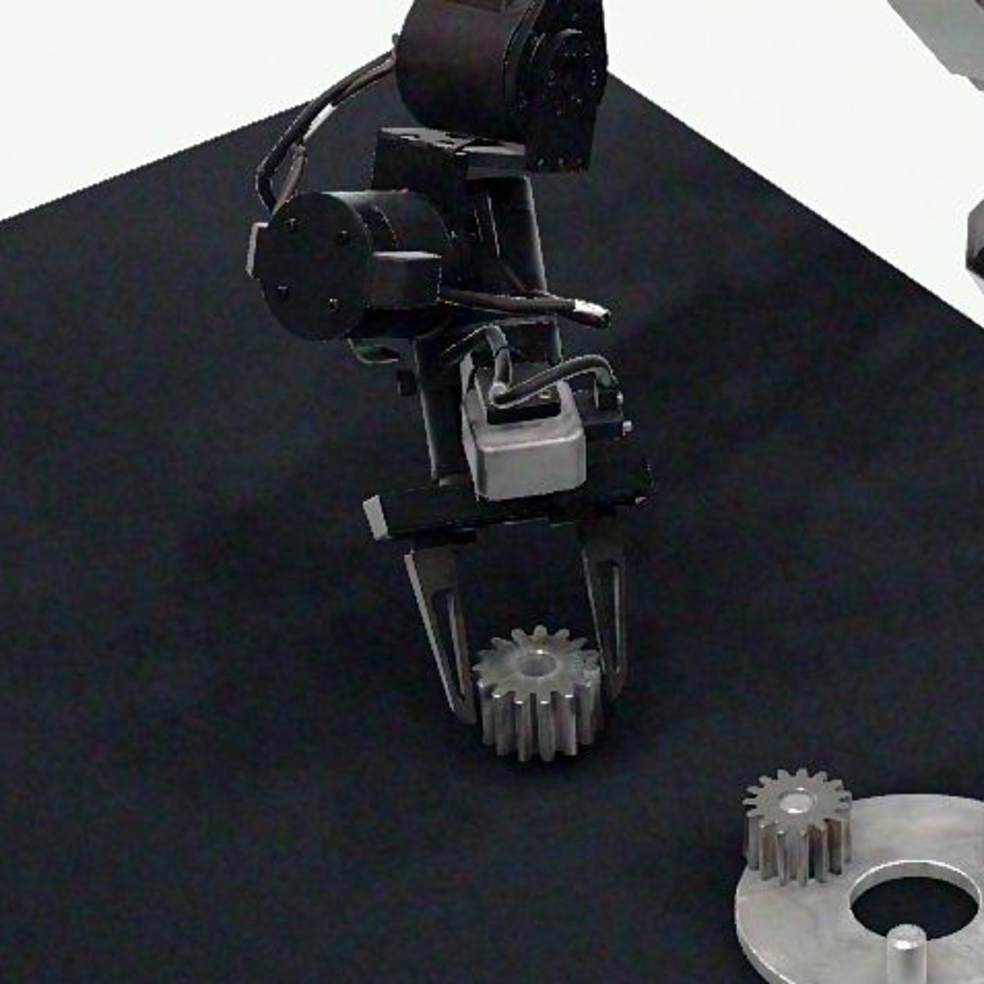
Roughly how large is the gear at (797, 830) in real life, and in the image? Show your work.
Physical span: about 4.3 cm
Opposite edges: (797, 771), (797, 880)
Span in the image = 880 - 771 = 109 px
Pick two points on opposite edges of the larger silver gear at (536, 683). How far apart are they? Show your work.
Physical span: about 5.0 cm
Opposite edges: (533, 635), (542, 756)
Span in the image = sqrt((542 - 533)^2 + (756 - 635)^2) = 121 px
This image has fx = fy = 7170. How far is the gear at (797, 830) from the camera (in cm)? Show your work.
Distance = focal length * physical span / span in the image = 7170 * 4.3 / 109 = 282.9 cm
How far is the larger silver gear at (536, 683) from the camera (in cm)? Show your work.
Distance = focal length * physical span / span in the image = 7170 * 5.0 / 121 = 296.3 cm
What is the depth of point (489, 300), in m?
2.774
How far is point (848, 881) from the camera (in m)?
2.745
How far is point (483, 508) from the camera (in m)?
2.796
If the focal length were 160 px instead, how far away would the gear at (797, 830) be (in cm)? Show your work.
Distance = focal length * physical span / span in the image = 160 * 4.3 / 109 = 6.3 cm
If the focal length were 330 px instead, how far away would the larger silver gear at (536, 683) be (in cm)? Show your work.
Distance = focal length * physical span / span in the image = 330 * 5.0 / 121 = 13.6 cm
